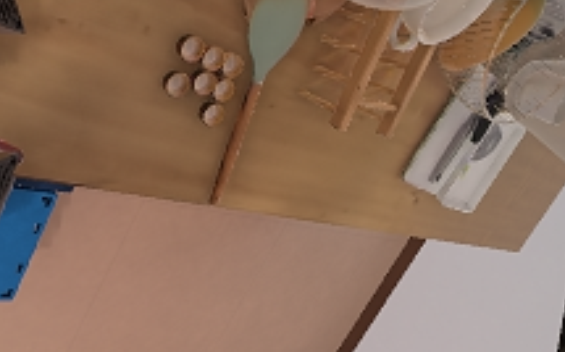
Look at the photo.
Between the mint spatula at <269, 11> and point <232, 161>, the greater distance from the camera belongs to point <232, 161>.
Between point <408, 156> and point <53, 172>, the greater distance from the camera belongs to point <408, 156>.
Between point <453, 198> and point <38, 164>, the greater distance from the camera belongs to point <453, 198>.
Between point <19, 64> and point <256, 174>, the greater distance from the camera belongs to point <256, 174>.
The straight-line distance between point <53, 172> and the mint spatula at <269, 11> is 31cm.
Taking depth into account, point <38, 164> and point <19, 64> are 11cm apart.
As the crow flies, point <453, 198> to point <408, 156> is 26cm.
